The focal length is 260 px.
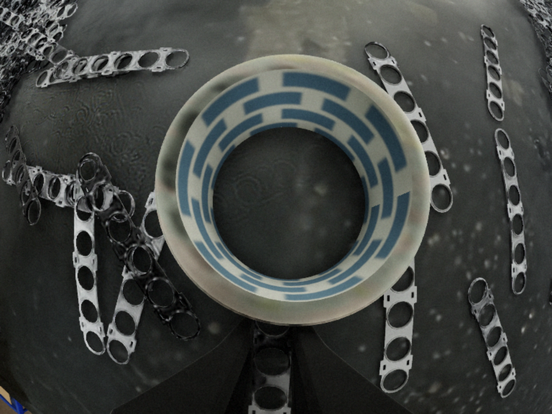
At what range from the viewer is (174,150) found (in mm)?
81

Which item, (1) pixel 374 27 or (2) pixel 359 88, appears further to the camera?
(1) pixel 374 27

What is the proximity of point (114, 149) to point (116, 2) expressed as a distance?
0.519 feet

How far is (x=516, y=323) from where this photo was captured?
0.117m

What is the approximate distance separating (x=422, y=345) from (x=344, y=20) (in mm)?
212

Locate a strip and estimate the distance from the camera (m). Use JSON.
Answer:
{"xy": [259, 377], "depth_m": 0.100}

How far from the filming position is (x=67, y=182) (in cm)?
12.7

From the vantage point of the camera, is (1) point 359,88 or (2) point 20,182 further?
(2) point 20,182

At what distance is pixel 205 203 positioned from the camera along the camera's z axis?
0.380 ft

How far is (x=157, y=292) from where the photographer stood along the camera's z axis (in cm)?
12.4

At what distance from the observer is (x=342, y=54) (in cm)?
14.3

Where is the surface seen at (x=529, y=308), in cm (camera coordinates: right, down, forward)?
(18.4, 7.4, 11.8)

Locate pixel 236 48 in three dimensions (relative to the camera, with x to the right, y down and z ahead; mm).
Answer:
(-24, -99, 144)

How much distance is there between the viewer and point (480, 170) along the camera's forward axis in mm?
132

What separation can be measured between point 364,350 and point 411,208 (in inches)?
3.35

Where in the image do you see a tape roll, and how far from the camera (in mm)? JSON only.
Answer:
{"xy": [194, 142], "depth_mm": 90}

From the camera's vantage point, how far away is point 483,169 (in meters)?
0.132

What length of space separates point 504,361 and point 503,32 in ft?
0.965
